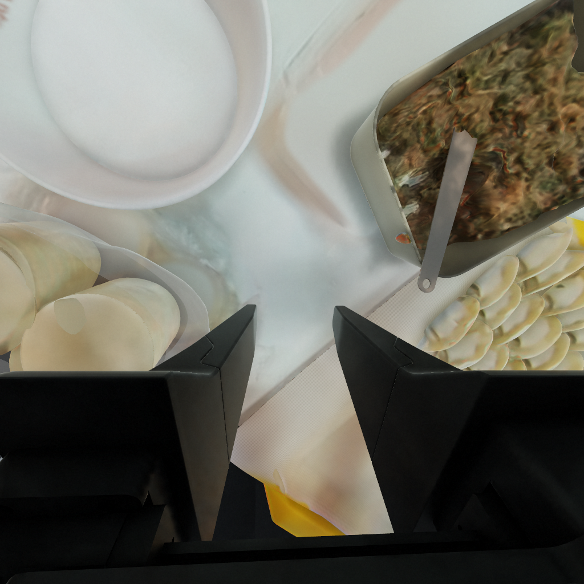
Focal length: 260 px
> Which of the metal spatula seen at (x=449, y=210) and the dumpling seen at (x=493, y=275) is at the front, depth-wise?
metal spatula
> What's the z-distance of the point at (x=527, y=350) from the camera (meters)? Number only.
0.248
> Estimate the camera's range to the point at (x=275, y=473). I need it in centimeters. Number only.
25.2
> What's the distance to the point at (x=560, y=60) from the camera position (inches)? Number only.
6.2
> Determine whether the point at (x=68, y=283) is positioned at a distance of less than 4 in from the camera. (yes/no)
No.
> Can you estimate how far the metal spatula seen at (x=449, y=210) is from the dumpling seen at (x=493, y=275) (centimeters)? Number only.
9.4
